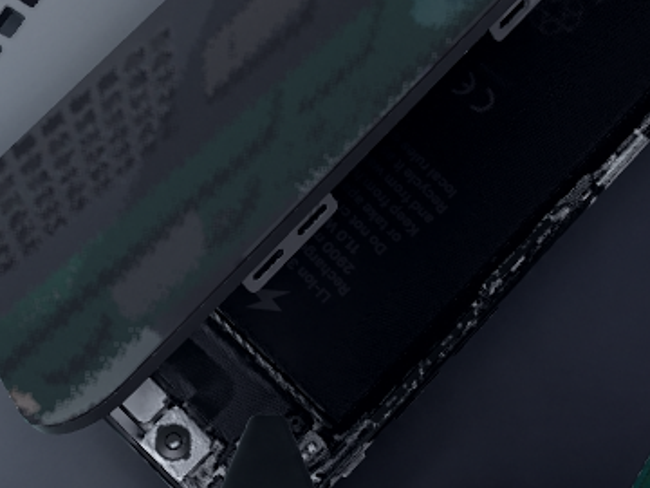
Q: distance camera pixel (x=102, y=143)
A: 128 mm
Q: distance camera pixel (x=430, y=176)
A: 152 mm
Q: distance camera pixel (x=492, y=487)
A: 149 mm
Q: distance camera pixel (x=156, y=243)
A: 101 mm
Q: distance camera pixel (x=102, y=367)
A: 90 mm
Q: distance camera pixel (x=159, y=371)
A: 145 mm
